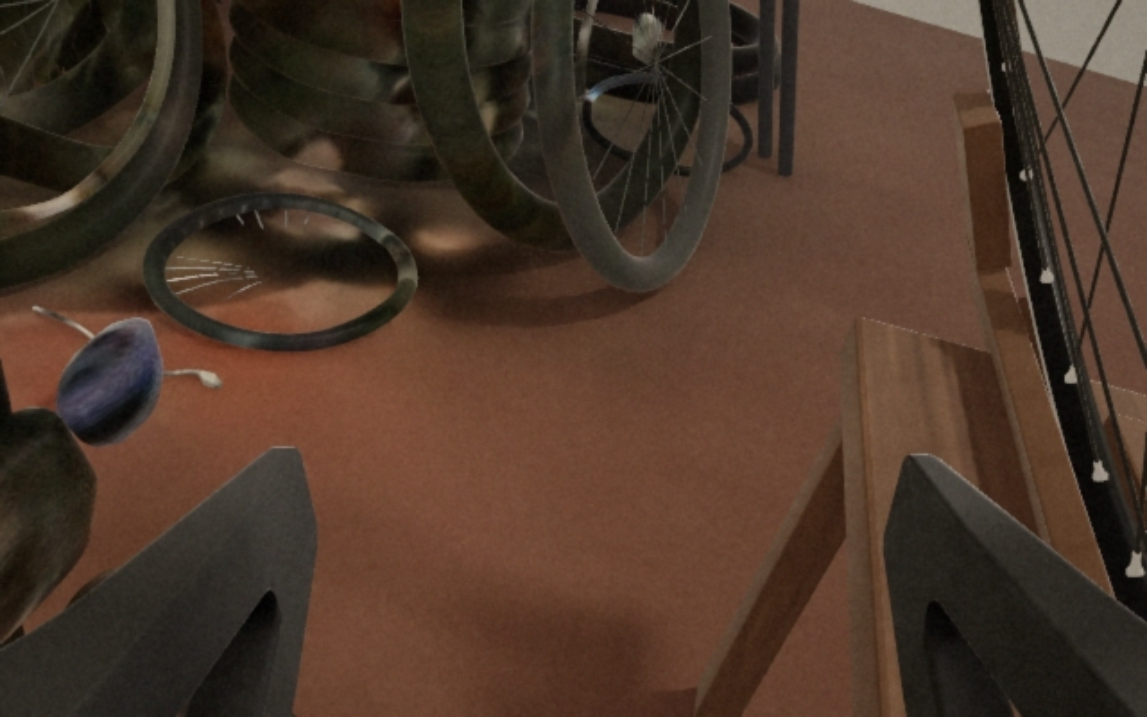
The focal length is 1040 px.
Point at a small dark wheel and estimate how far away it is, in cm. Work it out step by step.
Position in the image: (189, 318)
Edge pixels: (142, 271), (417, 271)
Apparent size = 417 - 142 = 275 px
Actual size ≈ 30.0 cm
Distance = focal length × actual size / apparent size = 1040 × 30.0 / 275 = 113.5 cm
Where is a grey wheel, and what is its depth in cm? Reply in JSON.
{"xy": [569, 174], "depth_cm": 107.4}
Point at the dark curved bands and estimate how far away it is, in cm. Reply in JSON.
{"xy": [348, 81], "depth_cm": 134.0}
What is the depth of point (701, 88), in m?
1.500
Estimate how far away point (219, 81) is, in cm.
138.7
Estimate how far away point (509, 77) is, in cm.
144.0
